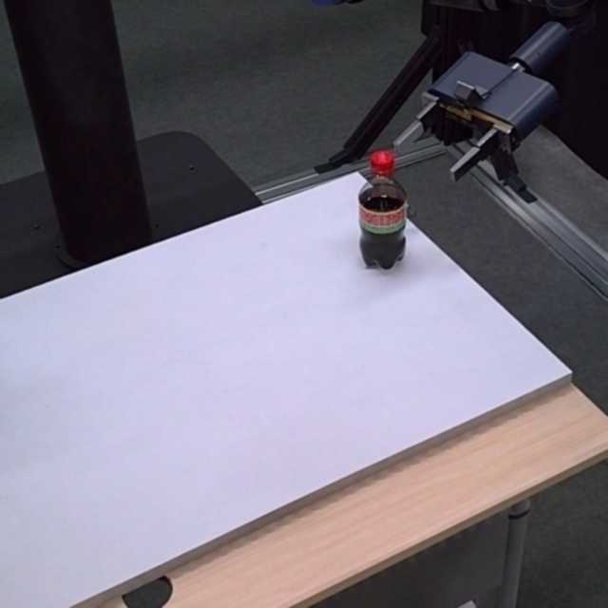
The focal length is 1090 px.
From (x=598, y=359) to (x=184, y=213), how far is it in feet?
2.981

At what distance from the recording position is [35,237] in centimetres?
198.2

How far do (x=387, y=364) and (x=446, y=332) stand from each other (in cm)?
9.2

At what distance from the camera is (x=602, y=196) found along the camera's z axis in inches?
105.58

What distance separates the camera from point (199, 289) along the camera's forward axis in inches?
56.47

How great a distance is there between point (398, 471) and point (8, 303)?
573 mm

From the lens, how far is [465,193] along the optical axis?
271.9 cm

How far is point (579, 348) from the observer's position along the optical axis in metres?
2.282

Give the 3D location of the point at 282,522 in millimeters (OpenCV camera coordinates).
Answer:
(-23, 233, 1166)

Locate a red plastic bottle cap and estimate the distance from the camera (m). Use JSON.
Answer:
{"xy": [386, 158], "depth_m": 1.356}

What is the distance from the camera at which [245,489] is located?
117.6 cm

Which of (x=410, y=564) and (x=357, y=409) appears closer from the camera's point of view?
(x=357, y=409)

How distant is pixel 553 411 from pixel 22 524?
1.996 feet

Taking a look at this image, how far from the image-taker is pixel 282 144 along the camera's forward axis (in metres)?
2.929

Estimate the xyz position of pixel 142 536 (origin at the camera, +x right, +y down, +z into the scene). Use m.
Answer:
(-0.169, 0.242, 1.136)

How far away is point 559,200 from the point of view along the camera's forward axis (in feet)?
8.779

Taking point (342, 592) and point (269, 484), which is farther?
point (342, 592)

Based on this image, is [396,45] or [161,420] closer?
[161,420]

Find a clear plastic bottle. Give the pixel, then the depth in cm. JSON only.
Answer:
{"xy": [386, 251], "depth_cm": 141.8}
